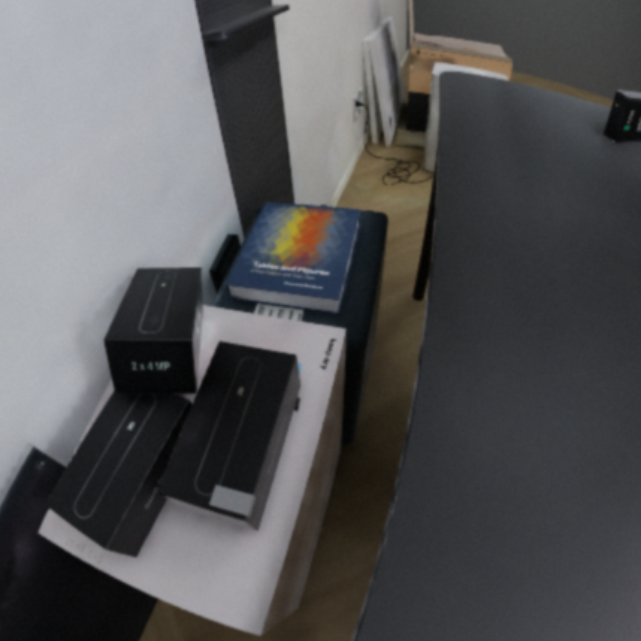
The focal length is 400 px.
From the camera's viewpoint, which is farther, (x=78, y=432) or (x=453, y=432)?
(x=78, y=432)

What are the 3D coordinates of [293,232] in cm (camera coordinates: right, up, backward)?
(-5.1, 17.0, -75.6)

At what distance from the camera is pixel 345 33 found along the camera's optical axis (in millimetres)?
1289

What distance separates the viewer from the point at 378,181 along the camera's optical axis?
1.76 m

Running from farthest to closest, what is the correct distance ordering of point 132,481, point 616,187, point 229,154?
point 229,154
point 616,187
point 132,481

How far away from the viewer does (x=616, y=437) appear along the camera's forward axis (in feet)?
0.83

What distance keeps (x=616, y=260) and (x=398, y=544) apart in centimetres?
38.4

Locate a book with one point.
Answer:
(290, 235)

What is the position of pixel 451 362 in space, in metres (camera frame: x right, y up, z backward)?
(0.104, -0.033, -0.305)

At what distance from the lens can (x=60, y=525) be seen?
398 mm

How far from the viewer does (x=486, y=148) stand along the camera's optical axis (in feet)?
1.69

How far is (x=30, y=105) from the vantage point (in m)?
0.30

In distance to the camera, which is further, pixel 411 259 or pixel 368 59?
pixel 368 59

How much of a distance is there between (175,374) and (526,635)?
1.352ft

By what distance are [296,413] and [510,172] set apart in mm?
429

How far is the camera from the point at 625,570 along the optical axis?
0.618ft

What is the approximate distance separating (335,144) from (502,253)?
1.28 metres

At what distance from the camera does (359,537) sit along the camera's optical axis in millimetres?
873
